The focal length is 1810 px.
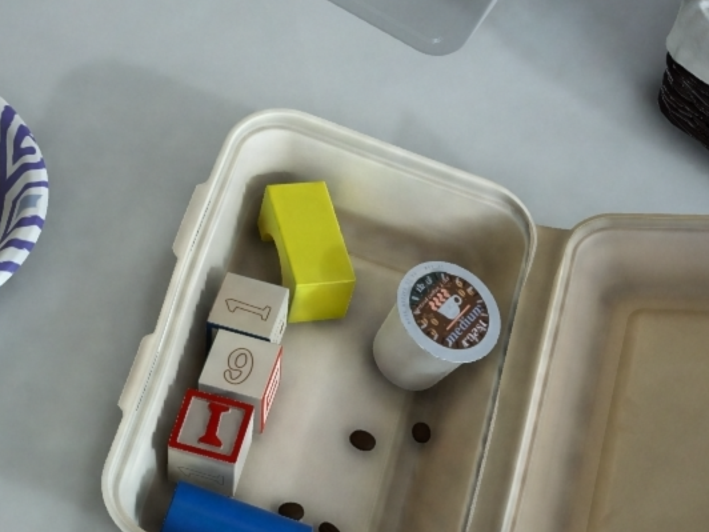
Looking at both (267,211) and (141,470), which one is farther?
(267,211)

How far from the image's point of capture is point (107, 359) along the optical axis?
816 mm

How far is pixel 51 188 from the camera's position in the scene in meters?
0.862

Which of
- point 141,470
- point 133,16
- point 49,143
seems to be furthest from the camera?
point 133,16

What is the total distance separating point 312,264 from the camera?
2.708 ft

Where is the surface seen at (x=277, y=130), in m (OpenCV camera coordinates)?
(-0.036, -0.064, 0.856)

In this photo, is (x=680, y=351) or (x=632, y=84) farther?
(x=632, y=84)

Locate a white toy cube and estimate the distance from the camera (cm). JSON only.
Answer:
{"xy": [240, 315], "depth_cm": 80.3}

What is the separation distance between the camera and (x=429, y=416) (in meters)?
0.834

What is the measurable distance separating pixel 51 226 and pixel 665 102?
13.23 inches

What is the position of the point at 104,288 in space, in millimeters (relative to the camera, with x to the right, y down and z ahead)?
(-116, 11, 837)

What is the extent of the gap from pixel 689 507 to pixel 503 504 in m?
0.081

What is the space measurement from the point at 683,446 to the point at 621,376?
4.8 centimetres

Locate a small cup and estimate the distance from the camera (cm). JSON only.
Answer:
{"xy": [432, 304], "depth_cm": 80.6}

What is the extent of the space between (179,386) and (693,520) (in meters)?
0.229

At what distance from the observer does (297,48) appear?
94.4 centimetres

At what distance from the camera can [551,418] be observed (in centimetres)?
80.1

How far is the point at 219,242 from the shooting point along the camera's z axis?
830mm

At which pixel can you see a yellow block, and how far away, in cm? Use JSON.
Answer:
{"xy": [324, 296], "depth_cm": 82.8}

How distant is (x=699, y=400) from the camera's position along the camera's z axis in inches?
31.83
